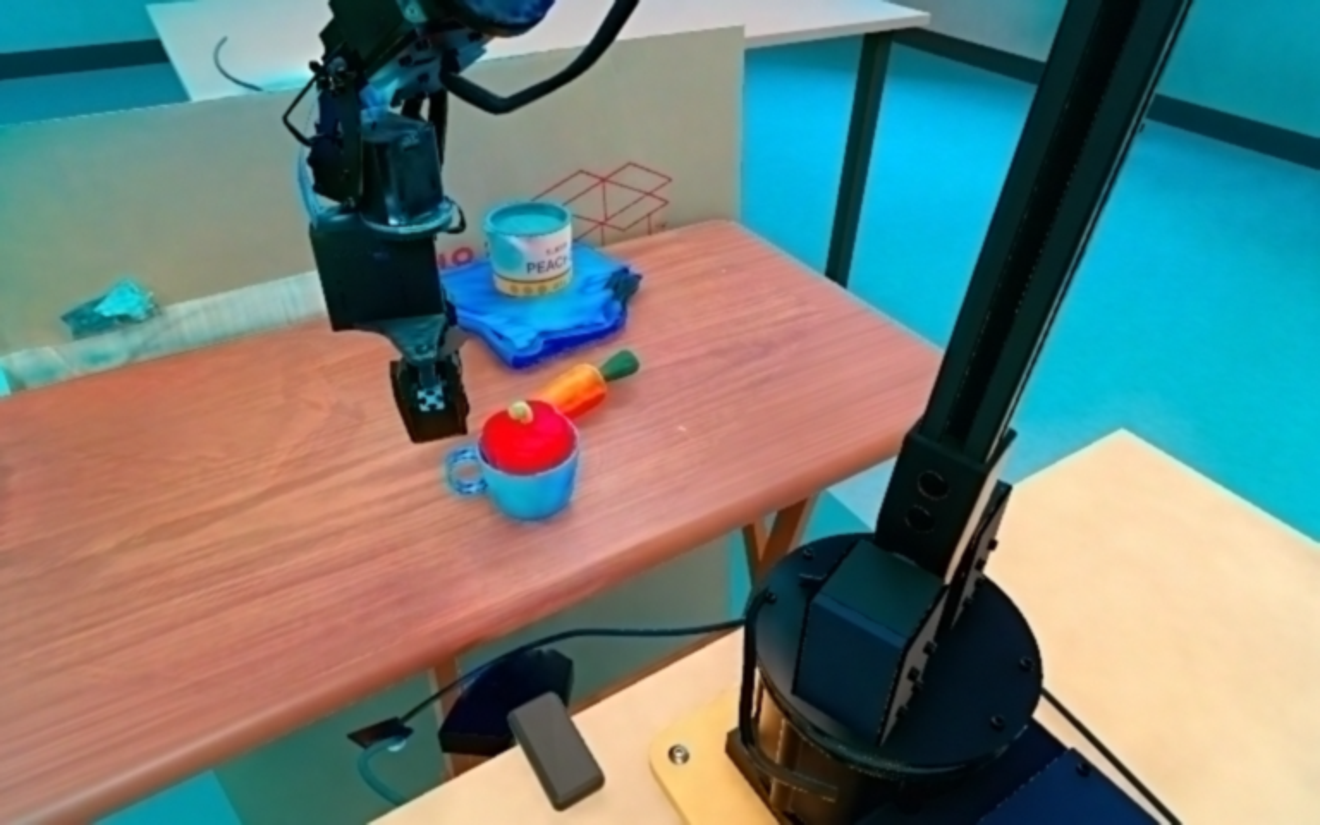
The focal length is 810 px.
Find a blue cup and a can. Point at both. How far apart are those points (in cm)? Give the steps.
Blue cup: pixel (547, 485), depth ≈ 42.2 cm
Can: pixel (528, 268), depth ≈ 59.8 cm
Gap in the image plane ≈ 14.9 cm
Depth gap = 59.8 - 42.2 = 17.6 cm
Total distance = √(gap in the image plane² + depth gap²) = √(14.9² + 17.6²) = 23.1 cm
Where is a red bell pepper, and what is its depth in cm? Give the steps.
Pixel: (528, 425)
Edge pixels: (481, 437), (575, 437)
Size in pixels = 575 - 481 = 94 px
Physical size ≈ 4.9 cm
Distance from the camera = focal length × physical size / size in pixels = 810 × 4.9 / 94 = 42.2 cm
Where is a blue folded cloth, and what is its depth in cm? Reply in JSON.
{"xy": [530, 323], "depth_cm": 57.3}
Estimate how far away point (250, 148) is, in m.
0.55
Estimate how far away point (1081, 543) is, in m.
0.45
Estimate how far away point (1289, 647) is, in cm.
40.2
